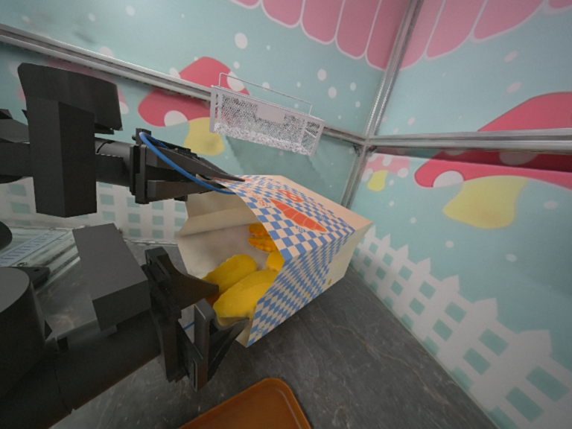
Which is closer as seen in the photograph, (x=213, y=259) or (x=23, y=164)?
(x=23, y=164)

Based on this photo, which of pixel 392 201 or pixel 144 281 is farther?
pixel 392 201

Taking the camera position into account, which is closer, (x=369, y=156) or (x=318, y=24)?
(x=318, y=24)

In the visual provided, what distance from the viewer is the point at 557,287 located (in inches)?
10.41

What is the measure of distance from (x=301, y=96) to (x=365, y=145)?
10.46 inches

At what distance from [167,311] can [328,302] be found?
1.216ft

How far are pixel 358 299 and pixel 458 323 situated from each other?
0.190 meters

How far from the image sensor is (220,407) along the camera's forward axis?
0.219 m

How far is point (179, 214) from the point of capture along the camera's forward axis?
57.1 cm

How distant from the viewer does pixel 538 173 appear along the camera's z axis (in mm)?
294

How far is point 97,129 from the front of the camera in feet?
0.711

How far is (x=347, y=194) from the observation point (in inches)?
26.79

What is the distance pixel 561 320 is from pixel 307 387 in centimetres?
37.4

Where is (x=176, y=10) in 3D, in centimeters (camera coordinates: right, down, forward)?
(-24.6, -46.2, 41.1)

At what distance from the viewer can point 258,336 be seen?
0.237 metres

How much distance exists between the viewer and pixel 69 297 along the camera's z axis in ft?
1.033

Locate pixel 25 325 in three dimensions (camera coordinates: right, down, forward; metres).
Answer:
(-0.144, 0.062, 0.101)
